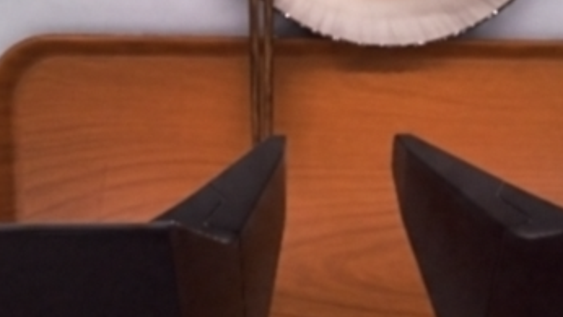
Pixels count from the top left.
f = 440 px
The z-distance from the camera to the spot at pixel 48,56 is 9.0 in.
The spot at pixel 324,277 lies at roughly 9.8 in from the camera.
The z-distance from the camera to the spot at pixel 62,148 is 9.4 in.
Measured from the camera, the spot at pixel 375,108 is 9.0 in away.
